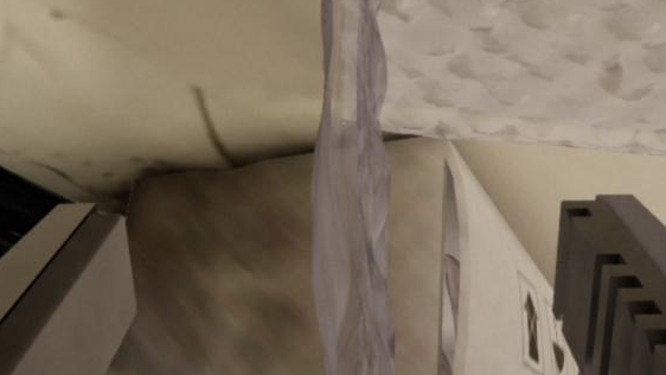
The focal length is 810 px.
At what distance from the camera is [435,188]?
179mm

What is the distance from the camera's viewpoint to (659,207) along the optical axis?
20.8 cm

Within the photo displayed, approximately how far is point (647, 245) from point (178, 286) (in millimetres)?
155

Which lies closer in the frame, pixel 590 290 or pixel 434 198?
pixel 590 290

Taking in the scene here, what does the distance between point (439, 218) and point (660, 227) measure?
0.106m

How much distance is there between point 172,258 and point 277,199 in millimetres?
33

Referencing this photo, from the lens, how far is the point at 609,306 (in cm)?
6.2

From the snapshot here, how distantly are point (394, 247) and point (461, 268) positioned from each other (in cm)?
1.8

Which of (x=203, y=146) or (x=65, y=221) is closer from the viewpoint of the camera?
(x=65, y=221)

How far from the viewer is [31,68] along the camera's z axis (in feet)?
0.587

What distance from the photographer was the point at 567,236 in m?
0.075

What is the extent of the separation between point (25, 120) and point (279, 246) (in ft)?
0.237

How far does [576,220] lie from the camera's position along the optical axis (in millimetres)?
72

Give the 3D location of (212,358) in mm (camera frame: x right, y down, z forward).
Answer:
(-28, 40, 191)

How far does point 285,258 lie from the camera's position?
19.2cm

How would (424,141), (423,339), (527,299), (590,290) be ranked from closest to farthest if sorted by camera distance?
1. (590,290)
2. (423,339)
3. (424,141)
4. (527,299)

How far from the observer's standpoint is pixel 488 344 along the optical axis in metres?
0.173

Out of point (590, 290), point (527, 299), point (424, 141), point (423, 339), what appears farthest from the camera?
point (527, 299)

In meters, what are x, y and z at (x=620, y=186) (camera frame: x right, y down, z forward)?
(0.073, 0.000, 0.201)

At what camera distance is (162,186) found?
223 mm

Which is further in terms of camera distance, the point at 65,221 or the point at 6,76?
the point at 6,76

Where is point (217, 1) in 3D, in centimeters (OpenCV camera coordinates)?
(-2.2, -3.5, 15.3)

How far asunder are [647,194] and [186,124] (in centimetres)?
11.7
